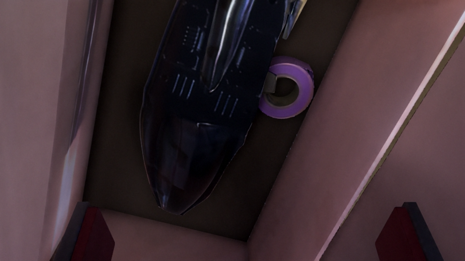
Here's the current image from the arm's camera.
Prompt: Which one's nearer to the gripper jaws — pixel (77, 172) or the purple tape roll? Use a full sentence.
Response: The hand is nearer to either pixel (77, 172) or the purple tape roll, and that one is the purple tape roll.

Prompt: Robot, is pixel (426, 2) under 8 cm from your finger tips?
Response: No

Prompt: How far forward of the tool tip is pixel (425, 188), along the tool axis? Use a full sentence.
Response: Pixel (425, 188) lies ahead of the gripper tips, along the gripper axis, by 3.4 cm.

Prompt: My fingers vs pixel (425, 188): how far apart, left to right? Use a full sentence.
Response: Taken left-right from the claw, pixel (425, 188) is located 8.0 cm to the right.

